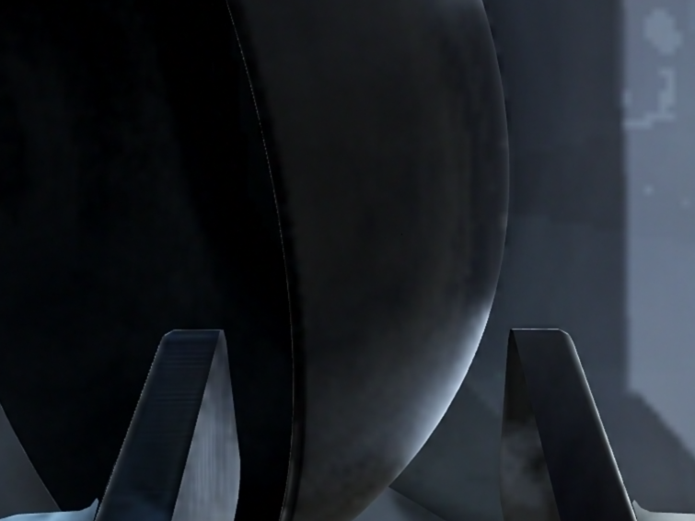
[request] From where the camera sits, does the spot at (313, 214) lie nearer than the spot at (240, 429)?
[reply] yes
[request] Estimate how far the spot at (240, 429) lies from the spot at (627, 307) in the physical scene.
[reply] 104mm
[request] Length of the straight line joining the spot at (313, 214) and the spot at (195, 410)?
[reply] 36mm
